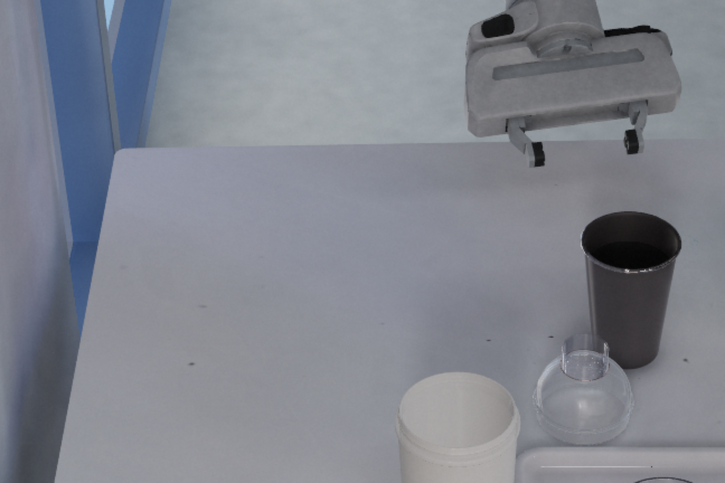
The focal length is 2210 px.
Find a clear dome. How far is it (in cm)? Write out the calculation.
Position in the image: (592, 386)
Endpoints: (547, 366), (627, 423)
Span in pixels = sqrt((627 - 547)^2 + (423 - 366)^2) = 98 px
Real span: about 8.6 cm
Distance from the camera = focal length * real span / span in pixels = 2210 * 8.6 / 98 = 193.9 cm
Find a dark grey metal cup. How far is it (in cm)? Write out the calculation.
Position in the image: (647, 263)
Endpoints: (631, 211), (631, 368)
Span in pixels = 368 - 211 = 157 px
Real span: about 14.3 cm
Distance from the camera = focal length * real span / span in pixels = 2210 * 14.3 / 157 = 201.3 cm
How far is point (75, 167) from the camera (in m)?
3.280
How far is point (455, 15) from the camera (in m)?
3.954
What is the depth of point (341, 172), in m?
2.280
